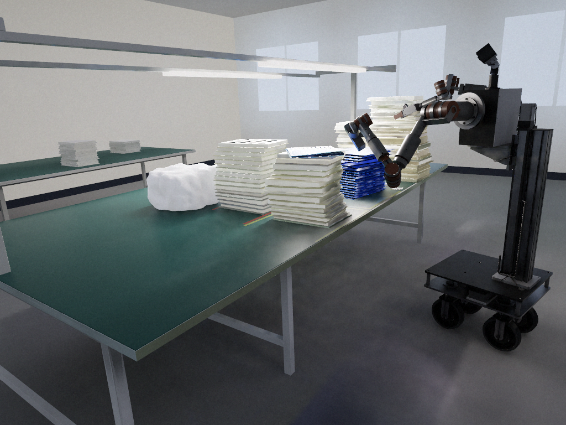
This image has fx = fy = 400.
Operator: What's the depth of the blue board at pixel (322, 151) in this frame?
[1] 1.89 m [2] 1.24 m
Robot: [1] 1.89 m
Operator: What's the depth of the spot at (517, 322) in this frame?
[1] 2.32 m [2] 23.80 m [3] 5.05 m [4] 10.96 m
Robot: [1] 2.32 m
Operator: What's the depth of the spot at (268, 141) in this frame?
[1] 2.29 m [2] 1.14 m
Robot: [1] 2.29 m
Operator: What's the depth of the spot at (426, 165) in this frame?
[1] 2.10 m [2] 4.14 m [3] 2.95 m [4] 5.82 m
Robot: [3] 2.95 m
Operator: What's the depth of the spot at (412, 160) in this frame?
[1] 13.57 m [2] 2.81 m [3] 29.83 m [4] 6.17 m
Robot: [2] 2.81 m
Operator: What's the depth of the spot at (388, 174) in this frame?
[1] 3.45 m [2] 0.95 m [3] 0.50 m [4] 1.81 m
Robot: [4] 1.81 m
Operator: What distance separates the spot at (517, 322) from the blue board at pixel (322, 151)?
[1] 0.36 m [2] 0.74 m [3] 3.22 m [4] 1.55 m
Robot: [4] 1.55 m
